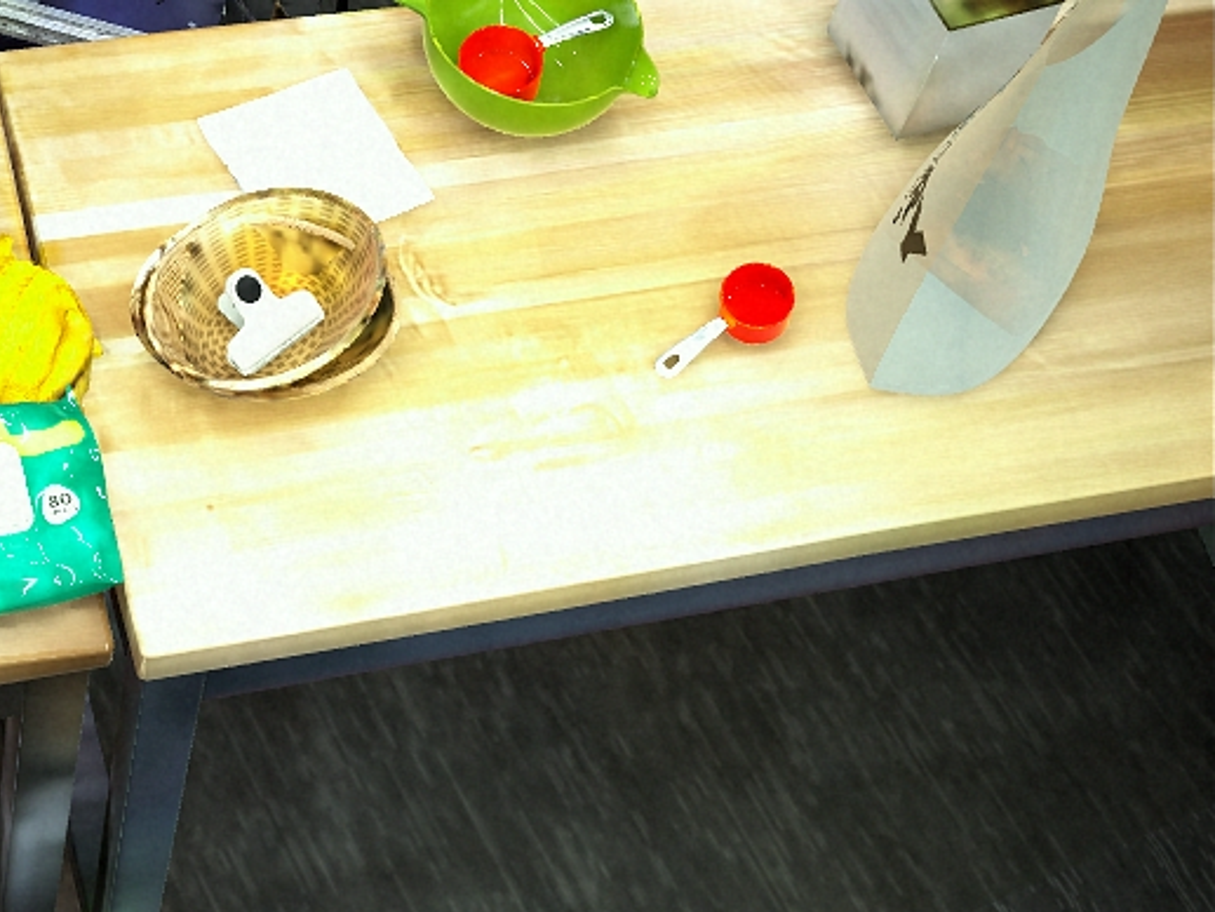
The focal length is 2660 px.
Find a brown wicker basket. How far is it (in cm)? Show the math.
Position in the image: (189, 257)
Opposite edges: (152, 344), (380, 231)
Size in pixels = sqrt((380 - 152)^2 + (344 - 231)^2) = 254 px
Real size ≈ 20.9 cm
Depth = focal length * real size / size in pixels = 2660 * 20.9 / 254 = 218.9 cm
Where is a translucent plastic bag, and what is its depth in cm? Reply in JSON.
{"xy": [1004, 240], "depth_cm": 202.5}
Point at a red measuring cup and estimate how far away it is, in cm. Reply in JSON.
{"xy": [504, 64], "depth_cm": 230.9}
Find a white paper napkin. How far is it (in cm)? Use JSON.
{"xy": [320, 111], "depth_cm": 228.2}
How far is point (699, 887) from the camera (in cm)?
302.6
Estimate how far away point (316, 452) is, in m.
2.105
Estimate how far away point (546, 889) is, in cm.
300.0
